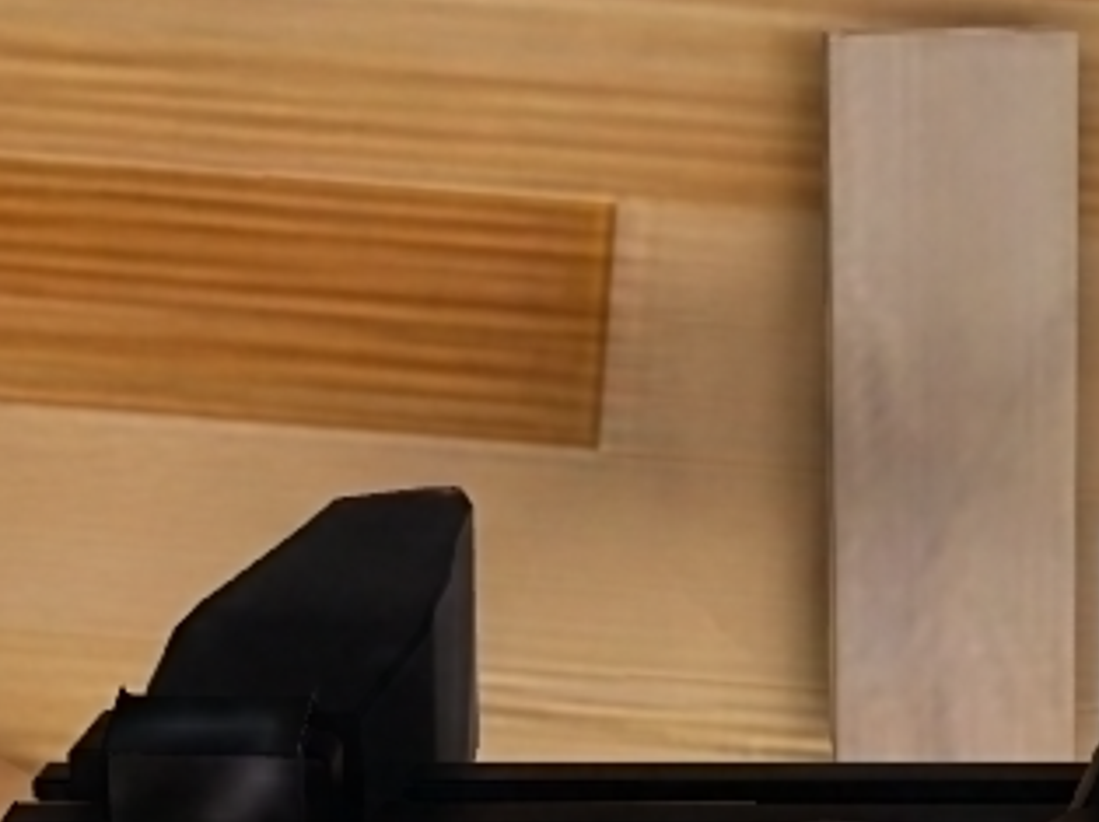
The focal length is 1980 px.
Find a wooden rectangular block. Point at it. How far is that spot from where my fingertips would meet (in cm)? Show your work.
Where the fingertips would meet: pixel (787, 614), depth ≈ 16.6 cm
Wooden rectangular block: pixel (915, 673), depth ≈ 23.8 cm
Ahead = object depth − fingertip depth = 23.8 − 16.6 = 7.2 cm
Right of the fingertips ≈ 1.9 cm
Down from the fingertips ≈ 2.1 cm
Straight-line distance = √(ahead² + right² + down²) = √(7.2² + 1.9² + 2.1²) = 7.7 cm
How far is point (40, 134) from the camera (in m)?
0.245
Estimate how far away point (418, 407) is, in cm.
24.9
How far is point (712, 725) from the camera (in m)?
0.254
